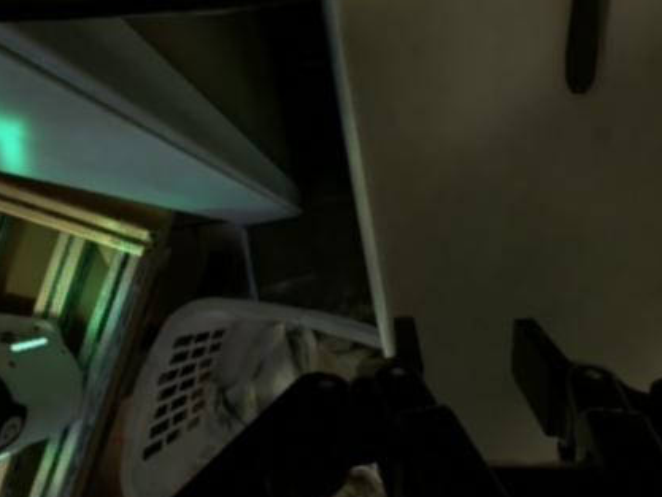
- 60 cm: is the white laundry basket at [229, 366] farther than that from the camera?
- Yes
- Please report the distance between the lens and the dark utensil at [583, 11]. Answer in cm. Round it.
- 24 cm or so.
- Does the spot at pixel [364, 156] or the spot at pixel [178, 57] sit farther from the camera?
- The spot at pixel [178, 57] is deeper.
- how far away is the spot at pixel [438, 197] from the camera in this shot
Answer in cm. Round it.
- Approximately 26 cm.
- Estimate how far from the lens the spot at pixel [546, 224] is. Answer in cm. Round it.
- Around 25 cm.
